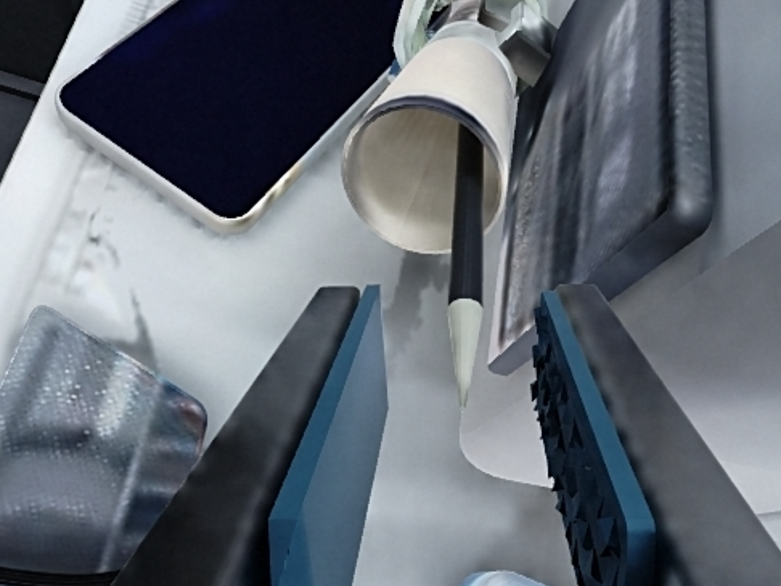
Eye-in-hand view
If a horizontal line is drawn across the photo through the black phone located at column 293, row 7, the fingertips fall below it.
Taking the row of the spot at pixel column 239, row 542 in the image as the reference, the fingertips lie above it.
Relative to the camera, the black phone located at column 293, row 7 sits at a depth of 25.7 cm.
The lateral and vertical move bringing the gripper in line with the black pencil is 0.2 cm to the right and 0.2 cm up.
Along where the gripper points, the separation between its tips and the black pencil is 4.3 cm.
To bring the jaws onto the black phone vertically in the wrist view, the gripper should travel 5.9 cm up.
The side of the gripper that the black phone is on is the left.
